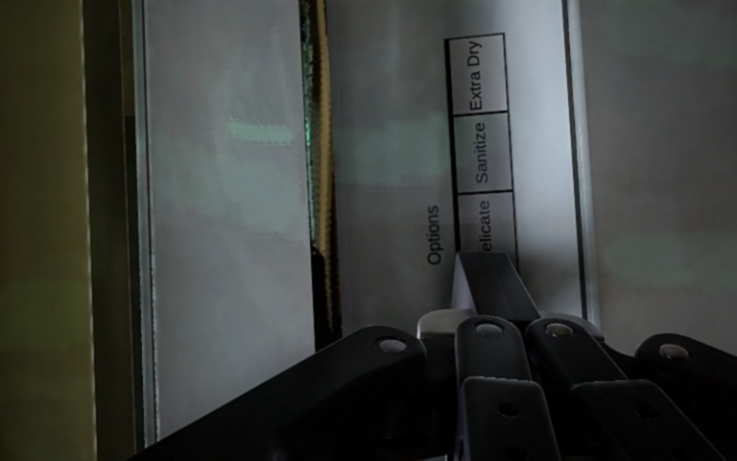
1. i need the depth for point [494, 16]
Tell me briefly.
Roughly 17.8 centimeters.
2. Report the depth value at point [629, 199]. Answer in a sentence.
The depth is 17.4 centimeters.
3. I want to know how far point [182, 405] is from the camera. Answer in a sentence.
I'd say 14.1 centimeters.
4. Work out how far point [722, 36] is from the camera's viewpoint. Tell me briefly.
Roughly 18.5 centimeters from the viewpoint.
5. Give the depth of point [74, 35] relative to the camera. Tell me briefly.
Somewhere near 16.5 centimeters.
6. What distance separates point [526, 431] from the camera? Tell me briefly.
Roughly 9.1 centimeters.
